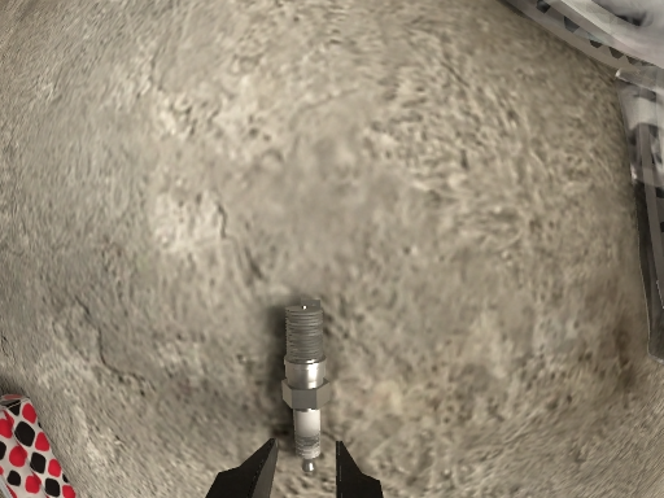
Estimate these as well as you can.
**Question:** Depth of the small red dotted carton located at (x=31, y=428) from the viewer?
**Answer:** Approximately 110 mm

**Question:** What's the straight distance from the small red dotted carton located at (x=31, y=428) over to the spark plug located at (x=304, y=394)?
**Answer:** Approximately 194 mm

**Question:** I need to know: is the spark plug located at (x=304, y=394) over 82 mm from the camera?
**Answer:** Yes

**Question:** Pixel (x=170, y=332) — depth?
**Answer:** Approximately 121 mm

**Question:** Give the depth of pixel (x=276, y=156) relative to the camera.
**Answer:** Approximately 122 mm

